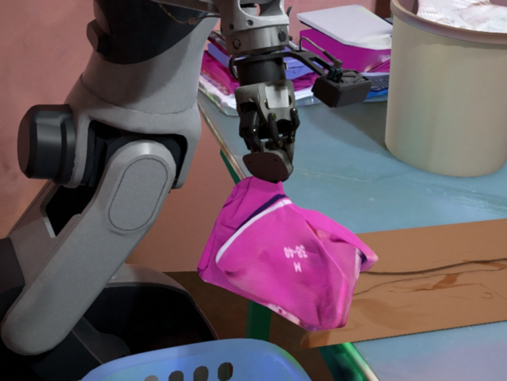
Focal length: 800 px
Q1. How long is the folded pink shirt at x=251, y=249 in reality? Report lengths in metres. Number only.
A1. 0.19

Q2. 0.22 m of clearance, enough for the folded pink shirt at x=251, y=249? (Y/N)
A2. Y

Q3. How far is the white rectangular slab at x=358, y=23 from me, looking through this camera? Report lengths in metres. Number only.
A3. 1.81

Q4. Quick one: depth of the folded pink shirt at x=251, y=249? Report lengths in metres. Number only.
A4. 0.96

